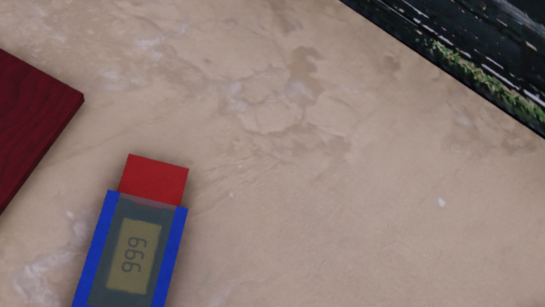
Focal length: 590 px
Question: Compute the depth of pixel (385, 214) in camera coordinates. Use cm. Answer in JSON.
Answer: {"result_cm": 38.8}

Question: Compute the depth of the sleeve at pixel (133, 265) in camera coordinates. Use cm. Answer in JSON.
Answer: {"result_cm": 31.8}

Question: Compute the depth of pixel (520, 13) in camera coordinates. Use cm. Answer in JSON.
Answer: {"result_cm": 47.6}

